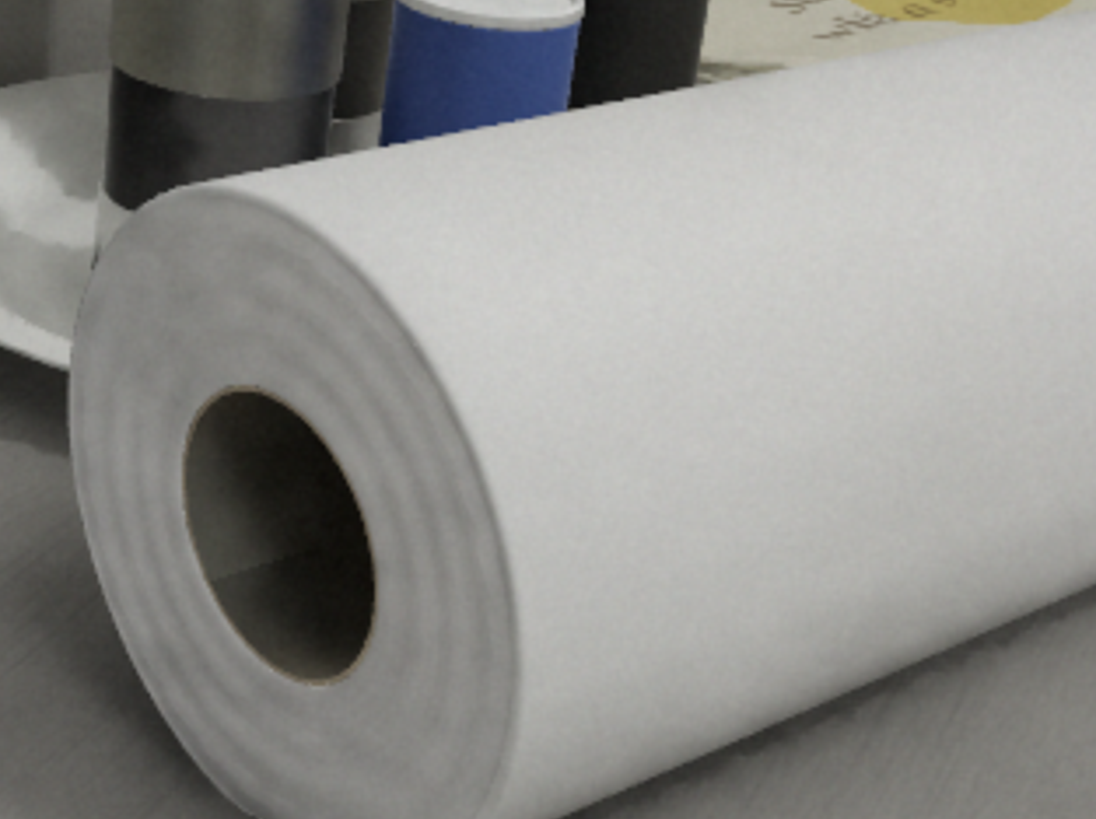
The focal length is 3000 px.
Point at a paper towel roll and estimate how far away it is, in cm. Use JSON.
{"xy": [551, 334], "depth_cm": 45.7}
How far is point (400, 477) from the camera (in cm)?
44.9
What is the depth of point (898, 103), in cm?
55.3
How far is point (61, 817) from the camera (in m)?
0.484
